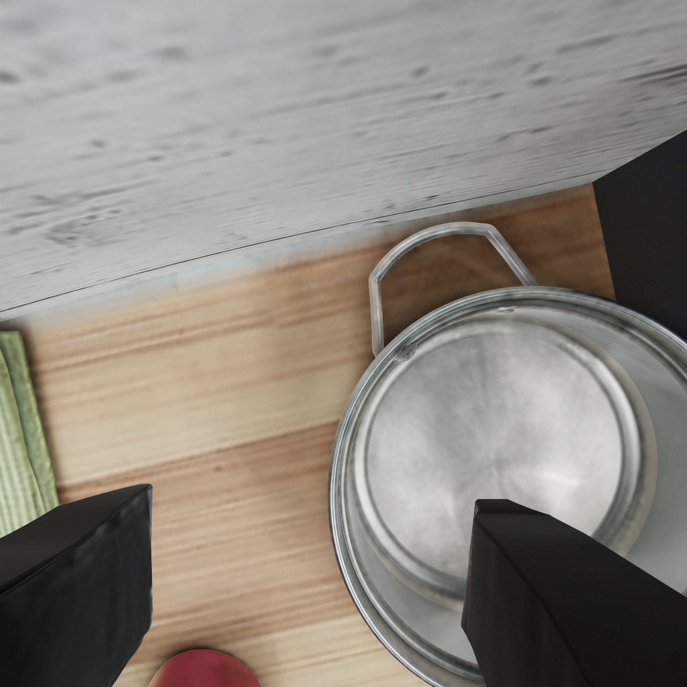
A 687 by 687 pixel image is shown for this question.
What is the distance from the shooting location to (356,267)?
0.397ft

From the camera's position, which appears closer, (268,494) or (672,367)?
(672,367)

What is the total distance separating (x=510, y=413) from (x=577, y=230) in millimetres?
57

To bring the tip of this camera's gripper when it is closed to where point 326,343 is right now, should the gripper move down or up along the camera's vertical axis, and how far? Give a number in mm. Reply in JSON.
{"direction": "up", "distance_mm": 36}

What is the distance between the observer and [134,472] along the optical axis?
0.409 feet

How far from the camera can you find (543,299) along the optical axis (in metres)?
0.09

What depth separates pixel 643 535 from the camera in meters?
0.12

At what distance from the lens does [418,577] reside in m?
0.12

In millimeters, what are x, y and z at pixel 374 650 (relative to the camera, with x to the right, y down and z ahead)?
(10, 96, 128)

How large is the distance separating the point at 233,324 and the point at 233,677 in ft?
0.34

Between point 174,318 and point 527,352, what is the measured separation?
0.346 feet

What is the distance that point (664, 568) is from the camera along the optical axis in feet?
0.35

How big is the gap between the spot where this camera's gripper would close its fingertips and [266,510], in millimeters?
62

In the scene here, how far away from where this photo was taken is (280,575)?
126 mm

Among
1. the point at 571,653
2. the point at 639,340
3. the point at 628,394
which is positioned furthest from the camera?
the point at 628,394

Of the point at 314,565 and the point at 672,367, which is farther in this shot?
the point at 314,565

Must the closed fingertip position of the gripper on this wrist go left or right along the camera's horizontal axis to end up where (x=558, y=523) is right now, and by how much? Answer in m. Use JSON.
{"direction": "right", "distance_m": 0.037}

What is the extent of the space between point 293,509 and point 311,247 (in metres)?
0.08

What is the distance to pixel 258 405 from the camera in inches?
4.86

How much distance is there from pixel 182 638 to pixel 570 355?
147mm

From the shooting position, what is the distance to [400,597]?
0.11m

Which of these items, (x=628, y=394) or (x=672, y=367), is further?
(x=628, y=394)

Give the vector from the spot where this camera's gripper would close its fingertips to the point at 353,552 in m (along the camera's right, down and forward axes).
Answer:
(0.009, 0.014, 0.030)

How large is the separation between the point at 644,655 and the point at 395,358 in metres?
0.07

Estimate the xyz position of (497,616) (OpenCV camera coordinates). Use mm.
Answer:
(20, 35, 52)

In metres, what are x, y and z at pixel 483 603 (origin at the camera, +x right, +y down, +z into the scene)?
(0.019, 0.036, 0.056)

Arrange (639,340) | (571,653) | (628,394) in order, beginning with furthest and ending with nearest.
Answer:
(628,394)
(639,340)
(571,653)
